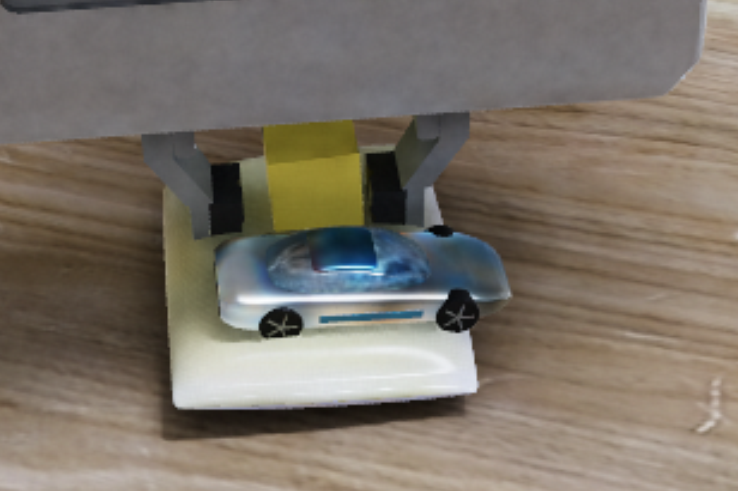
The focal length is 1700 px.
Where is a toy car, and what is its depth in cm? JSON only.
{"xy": [305, 274], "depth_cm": 42.9}
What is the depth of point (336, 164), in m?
0.450
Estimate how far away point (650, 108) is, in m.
0.519
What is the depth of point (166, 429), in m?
0.433
